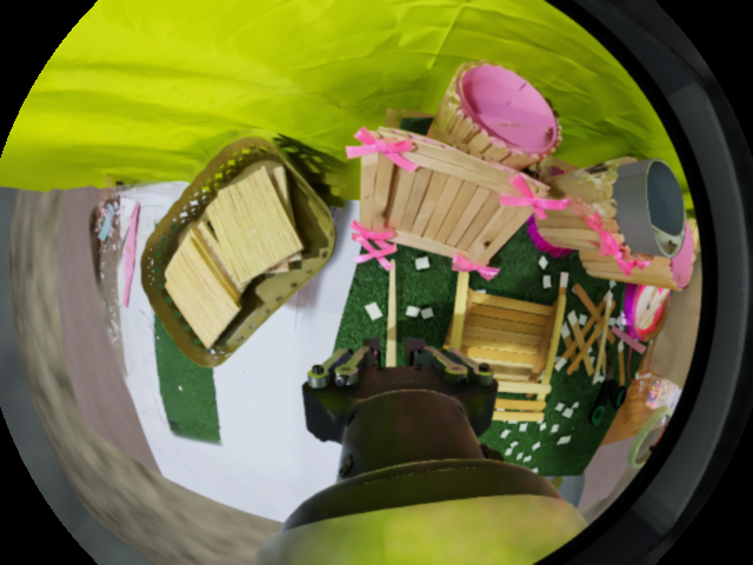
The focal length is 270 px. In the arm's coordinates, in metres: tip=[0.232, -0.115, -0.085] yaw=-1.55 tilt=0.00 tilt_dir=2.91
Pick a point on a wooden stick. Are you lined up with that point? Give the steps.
Wooden stick: pixel (392, 317)
Where the gripper would land: (390, 335)
Gap right in the picture ≈ 0.001 m
Gap up in the picture ≈ 0.017 m
Picture right, in the arm's axes = (cos(yaw), sin(yaw)) = (cos(-1.55), sin(-1.55)) = (0.021, -1.000)
Picture up, in the arm's axes = (-sin(yaw), cos(yaw)) = (1.000, 0.021)
Move = gap right · picture right + gap up · picture up = 0.001 · (0.021, -1.000) + 0.017 · (1.000, 0.021) = (0.017, -0.001) m
New position = tip + move = (0.232, -0.115) + (0.017, -0.001) = (0.249, -0.116) m
Distance to move = √(0.017² + (-0.001)²) = 0.017 m
Lined up (within 0.02 m)? 0.017 < 0.02, so yes
